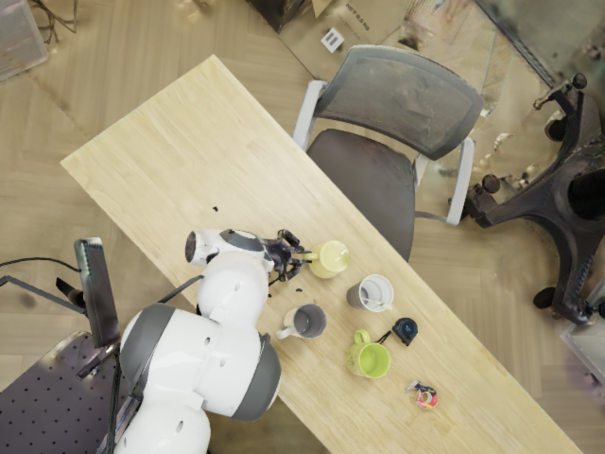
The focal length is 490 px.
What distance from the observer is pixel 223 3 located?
7.170 feet

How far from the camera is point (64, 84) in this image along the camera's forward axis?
6.297ft

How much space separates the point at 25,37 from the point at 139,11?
20.04 inches

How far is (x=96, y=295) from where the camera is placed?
2.492 ft

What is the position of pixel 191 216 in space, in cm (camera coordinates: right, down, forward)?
(-28.8, -2.8, 126.0)

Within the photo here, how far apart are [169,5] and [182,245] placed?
1364 millimetres

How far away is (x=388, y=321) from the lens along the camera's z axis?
134.2 centimetres

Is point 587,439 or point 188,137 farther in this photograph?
point 587,439

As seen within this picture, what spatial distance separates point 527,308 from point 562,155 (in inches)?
28.30

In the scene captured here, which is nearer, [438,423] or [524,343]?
[438,423]

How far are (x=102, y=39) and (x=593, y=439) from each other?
9.055 feet

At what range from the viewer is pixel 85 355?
1.05 metres

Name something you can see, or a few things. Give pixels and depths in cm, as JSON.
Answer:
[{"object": "green cup", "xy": [363, 355], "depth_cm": 128.9}, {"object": "office chair", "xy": [387, 89], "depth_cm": 145.4}, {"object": "tape measure", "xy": [402, 331], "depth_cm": 131.0}, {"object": "tape dispenser", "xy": [416, 383], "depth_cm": 130.5}, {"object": "yellow cup", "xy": [327, 262], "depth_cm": 124.0}]

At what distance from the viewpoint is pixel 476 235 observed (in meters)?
2.27

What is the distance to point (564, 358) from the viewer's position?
225.5 centimetres

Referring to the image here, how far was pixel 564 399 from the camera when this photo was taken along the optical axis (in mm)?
2208

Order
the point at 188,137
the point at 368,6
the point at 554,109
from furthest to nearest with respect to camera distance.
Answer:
the point at 554,109
the point at 368,6
the point at 188,137

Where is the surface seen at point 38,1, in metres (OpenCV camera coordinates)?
(-1.064, -0.908, 1.958)
